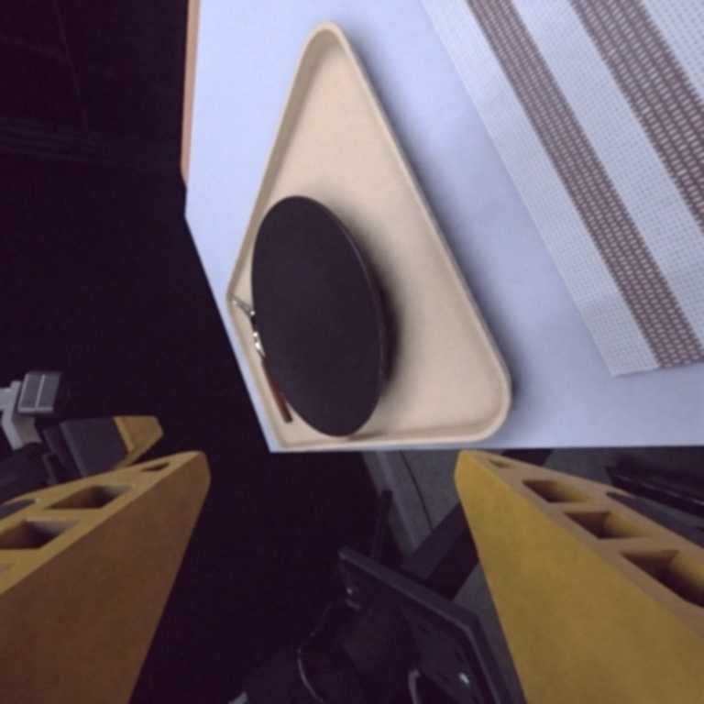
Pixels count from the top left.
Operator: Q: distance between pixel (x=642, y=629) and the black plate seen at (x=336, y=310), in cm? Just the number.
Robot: 20.1
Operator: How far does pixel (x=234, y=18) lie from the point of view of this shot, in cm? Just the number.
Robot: 25.0
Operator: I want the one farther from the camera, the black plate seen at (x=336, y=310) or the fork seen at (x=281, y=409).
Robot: fork
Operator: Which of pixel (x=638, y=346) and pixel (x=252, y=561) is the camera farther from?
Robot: pixel (x=252, y=561)
